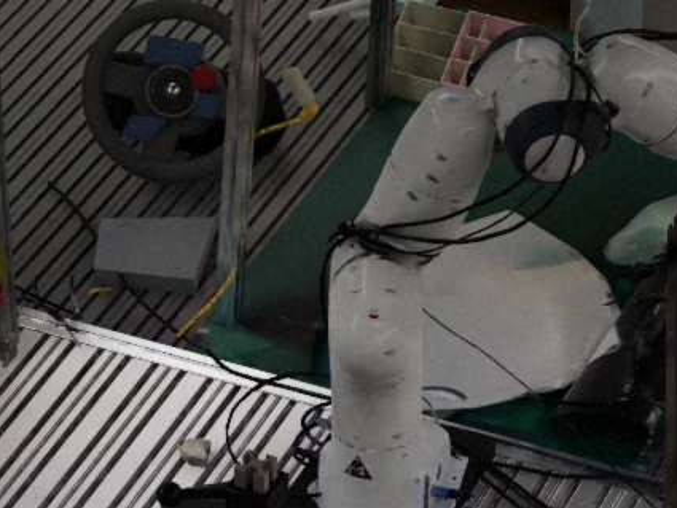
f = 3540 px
Estimate depth: the grey box near x=172, y=239. Give it in m.
4.92 m.
Does the grey box near x=172, y=239 have a width larger than 0.2 m?
No.
